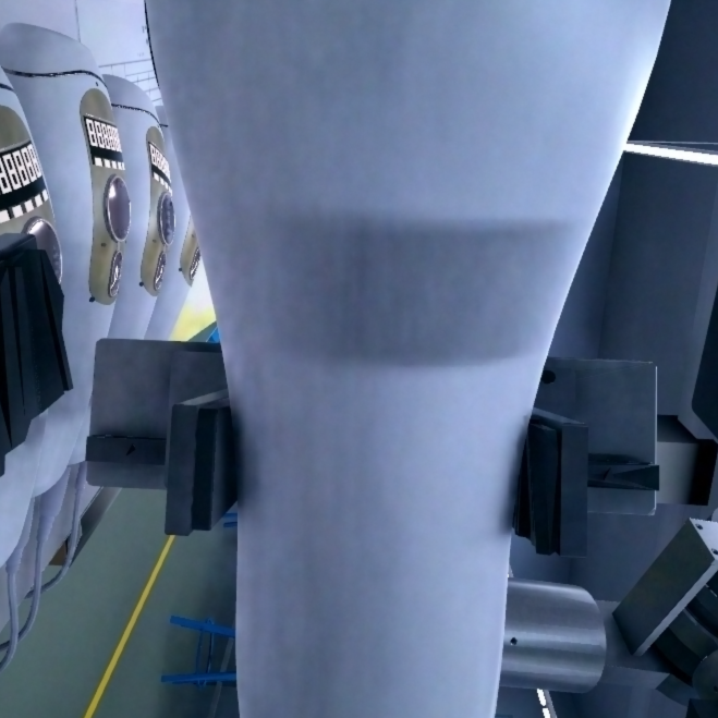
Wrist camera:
1. Depth of the spot at pixel (392,631) from the viewer in cm?
11.0 cm
2. I'm trying to tell which is farther from the camera, the spot at pixel (430,665) or the spot at pixel (450,204).
The spot at pixel (430,665)
3. Give me the depth of the spot at pixel (577,233). Report lengths in cm.
10.1 cm
4. If you measured straight from the spot at pixel (430,665) to the spot at pixel (450,204) with a ruler, what would you get in cm?
7.1 cm
5. Depth reading at the spot at pixel (331,466) in cm?
10.5 cm
